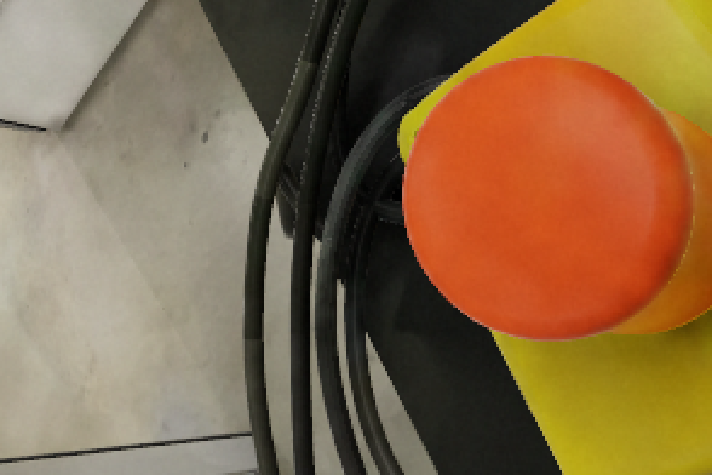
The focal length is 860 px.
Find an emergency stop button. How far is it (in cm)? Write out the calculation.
Pixel: (657, 236)
Opposite edges: (576, 58), (576, 338)
Size in the image = 338 - 58 = 280 px
Physical size ≈ 3.5 cm
Distance from the camera = focal length · physical size / size in the image = 860 · 3.5 / 280 = 10.8 cm
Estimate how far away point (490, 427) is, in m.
0.210
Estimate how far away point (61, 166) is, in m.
1.897
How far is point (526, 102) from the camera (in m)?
0.110
